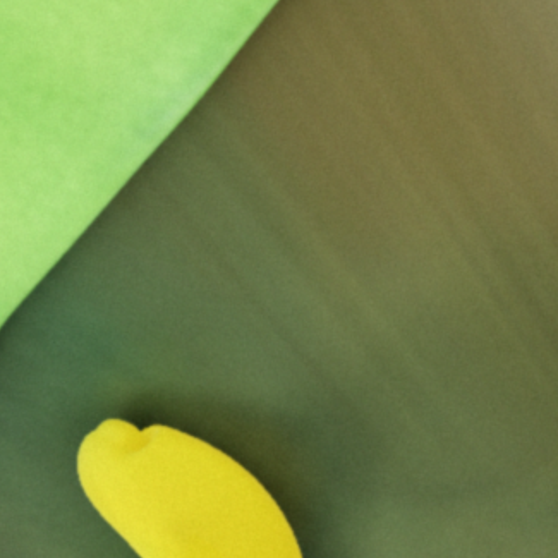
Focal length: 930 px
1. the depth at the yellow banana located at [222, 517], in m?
Approximately 0.124 m.
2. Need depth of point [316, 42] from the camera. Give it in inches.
Approximately 4.2 in.
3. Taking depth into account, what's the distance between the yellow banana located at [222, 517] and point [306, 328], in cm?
Approximately 2.8 cm.
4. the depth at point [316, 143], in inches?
Approximately 4.4 in.
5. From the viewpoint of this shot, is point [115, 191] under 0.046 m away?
No.
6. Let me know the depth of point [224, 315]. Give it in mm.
Approximately 126 mm.
